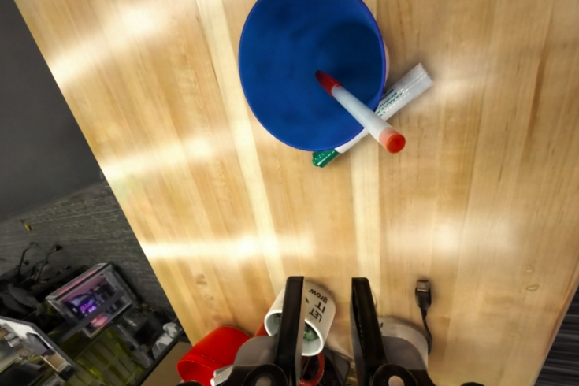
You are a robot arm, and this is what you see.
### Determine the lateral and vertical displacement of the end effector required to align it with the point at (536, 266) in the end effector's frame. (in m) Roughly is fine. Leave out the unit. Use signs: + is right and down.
0.19, 0.07

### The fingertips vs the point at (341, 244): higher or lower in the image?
lower

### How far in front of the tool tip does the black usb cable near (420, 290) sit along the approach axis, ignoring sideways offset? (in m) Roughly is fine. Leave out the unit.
0.13

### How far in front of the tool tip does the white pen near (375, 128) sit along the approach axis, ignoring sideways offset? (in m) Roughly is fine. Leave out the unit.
0.03

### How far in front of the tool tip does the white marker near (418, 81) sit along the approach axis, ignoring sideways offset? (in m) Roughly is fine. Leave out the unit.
0.12

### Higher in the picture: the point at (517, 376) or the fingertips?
the fingertips

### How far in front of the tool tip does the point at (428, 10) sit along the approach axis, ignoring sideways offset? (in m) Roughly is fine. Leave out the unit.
0.13

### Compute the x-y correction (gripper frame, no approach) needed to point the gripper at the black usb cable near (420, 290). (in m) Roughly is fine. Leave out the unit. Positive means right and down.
0.11, 0.13

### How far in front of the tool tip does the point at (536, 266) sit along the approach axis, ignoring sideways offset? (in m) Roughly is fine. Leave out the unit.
0.10

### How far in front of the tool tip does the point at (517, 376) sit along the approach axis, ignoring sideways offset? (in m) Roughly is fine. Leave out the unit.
0.10

